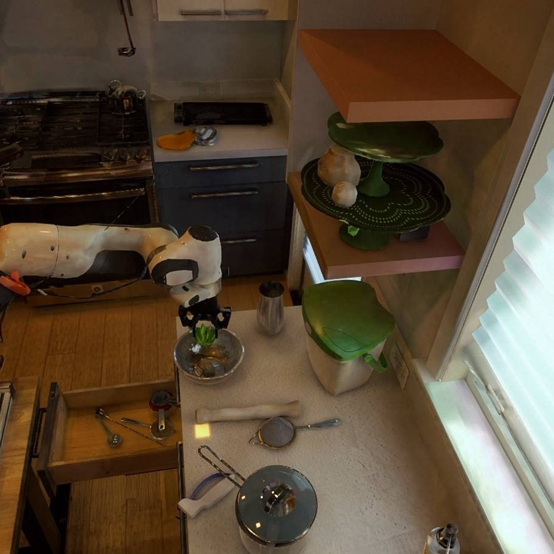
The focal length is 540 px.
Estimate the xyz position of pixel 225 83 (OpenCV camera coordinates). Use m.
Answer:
(-0.290, -1.083, 2.993)

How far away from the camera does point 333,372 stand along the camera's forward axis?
1417 millimetres

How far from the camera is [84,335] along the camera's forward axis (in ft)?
9.32

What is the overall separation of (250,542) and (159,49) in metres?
2.51

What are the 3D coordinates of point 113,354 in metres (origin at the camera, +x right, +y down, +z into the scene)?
(-0.839, 0.399, 2.750)

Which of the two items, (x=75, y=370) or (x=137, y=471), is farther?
(x=75, y=370)

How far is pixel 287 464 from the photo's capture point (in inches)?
52.57

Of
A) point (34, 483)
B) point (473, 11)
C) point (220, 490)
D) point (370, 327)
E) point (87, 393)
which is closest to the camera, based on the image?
point (473, 11)

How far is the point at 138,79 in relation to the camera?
289.8 cm

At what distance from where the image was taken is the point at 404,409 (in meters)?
1.48

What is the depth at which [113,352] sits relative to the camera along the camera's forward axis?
2762 mm

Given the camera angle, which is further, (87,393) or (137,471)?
(87,393)

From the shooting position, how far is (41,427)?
241.3cm

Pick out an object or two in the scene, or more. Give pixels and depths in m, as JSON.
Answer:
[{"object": "open drawer", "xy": [64, 442], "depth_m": 1.693}, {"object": "rolling pin", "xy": [206, 416], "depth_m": 1.391}, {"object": "white bin", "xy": [350, 340], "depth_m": 1.359}, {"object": "pot lid", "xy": [270, 505], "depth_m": 1.103}, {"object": "green tiered cake stand", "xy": [422, 205], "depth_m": 1.078}]

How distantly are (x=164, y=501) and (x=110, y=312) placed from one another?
1.17 m

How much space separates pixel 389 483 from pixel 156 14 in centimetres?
217.6

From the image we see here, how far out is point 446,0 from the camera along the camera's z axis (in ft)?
3.79

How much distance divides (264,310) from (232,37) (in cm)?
187.9
